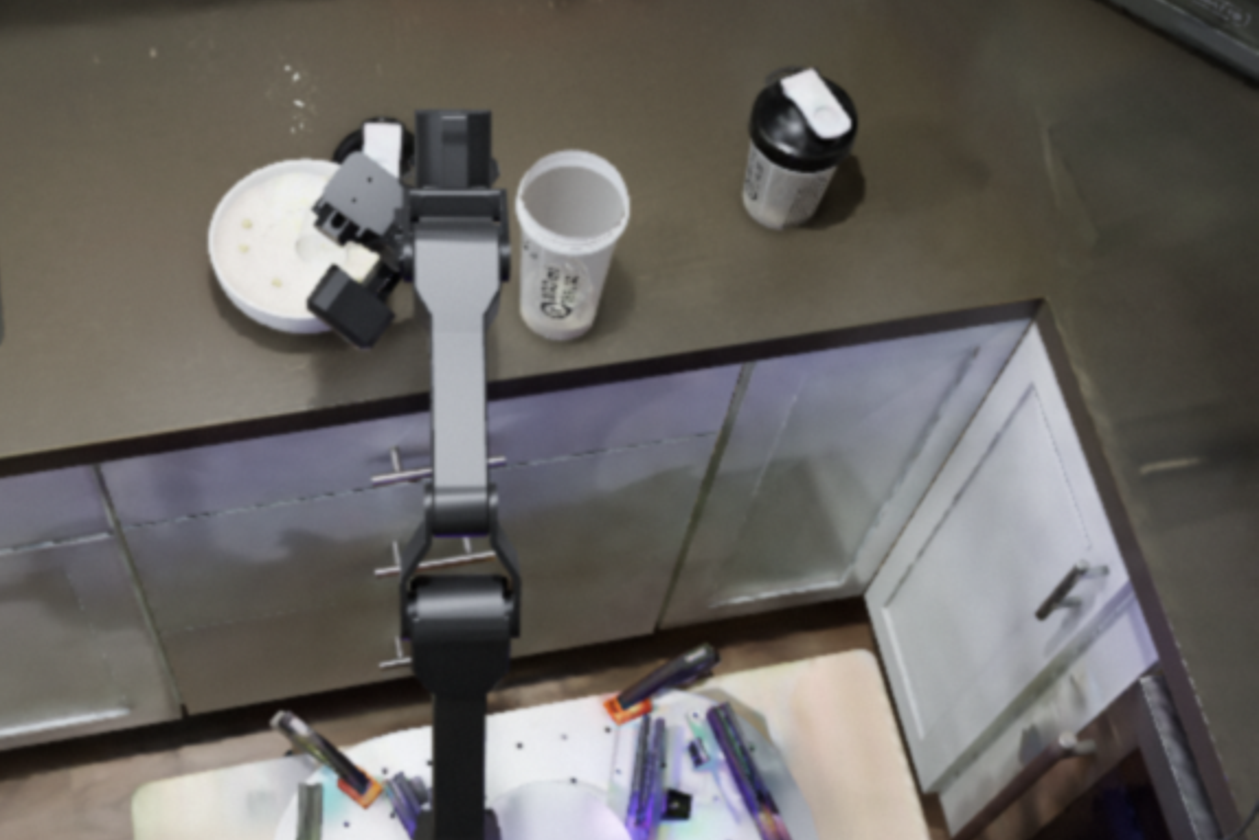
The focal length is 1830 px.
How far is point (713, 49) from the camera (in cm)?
181.8
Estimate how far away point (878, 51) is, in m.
1.831
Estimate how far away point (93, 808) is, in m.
2.375
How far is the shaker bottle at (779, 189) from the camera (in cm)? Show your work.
True size ≈ 7.0 cm
Endpoints: (745, 178), (818, 203)
Apparent size = √((818 - 745)² + (203 - 178)²) = 77 px
Depth = focal length × true size / apparent size = 1830 × 7.0 / 77 = 166.4 cm
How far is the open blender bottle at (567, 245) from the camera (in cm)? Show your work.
True size ≈ 8.0 cm
Endpoints: (522, 245), (616, 245)
Apparent size = 616 - 522 = 94 px
Depth = focal length × true size / apparent size = 1830 × 8.0 / 94 = 155.7 cm
